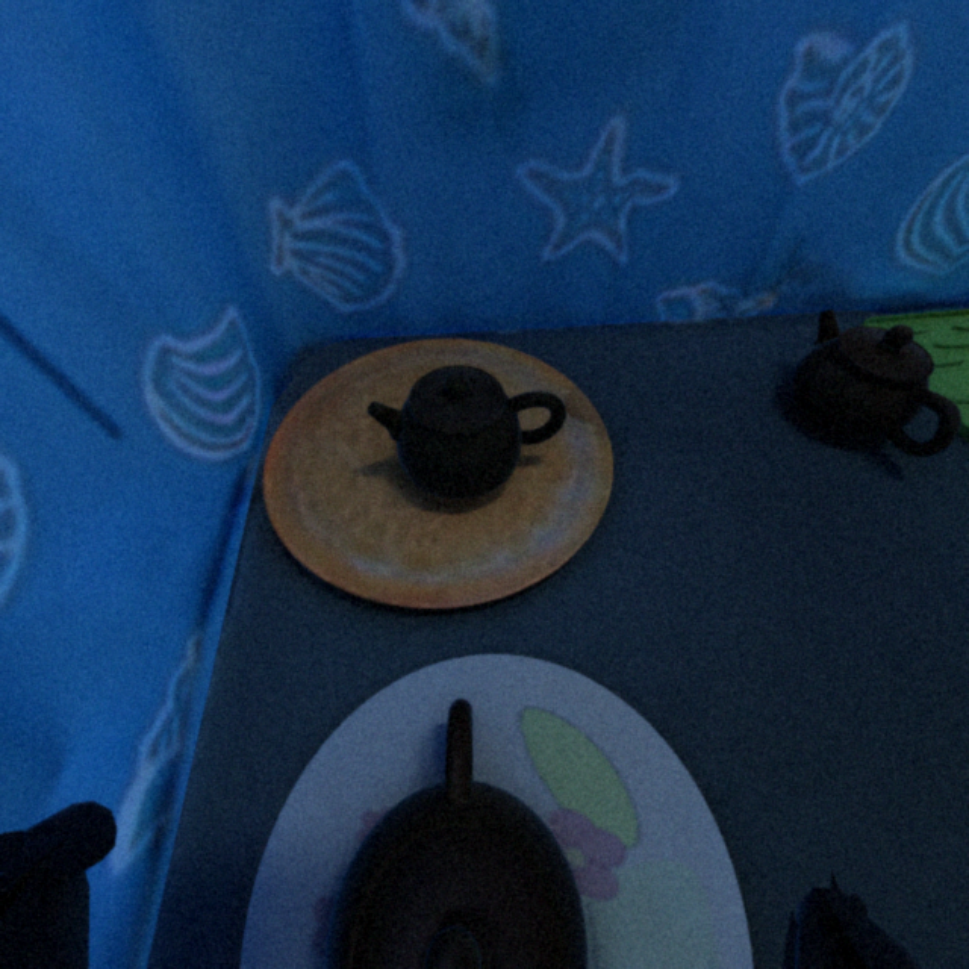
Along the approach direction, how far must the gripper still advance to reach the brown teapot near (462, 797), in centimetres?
5.7 centimetres
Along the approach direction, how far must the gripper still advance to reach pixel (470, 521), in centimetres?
17.6 centimetres
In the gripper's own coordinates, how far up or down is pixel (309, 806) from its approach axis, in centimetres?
Down by 5.3 centimetres
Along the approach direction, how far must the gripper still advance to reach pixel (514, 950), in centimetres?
2.8 centimetres
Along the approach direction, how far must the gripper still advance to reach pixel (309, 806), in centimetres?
9.3 centimetres
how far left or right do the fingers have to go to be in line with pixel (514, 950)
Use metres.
Right by 0.015 metres
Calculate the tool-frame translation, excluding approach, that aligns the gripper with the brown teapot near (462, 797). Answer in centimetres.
Left by 0.1 centimetres, down by 2.4 centimetres
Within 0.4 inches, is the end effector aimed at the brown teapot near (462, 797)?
No
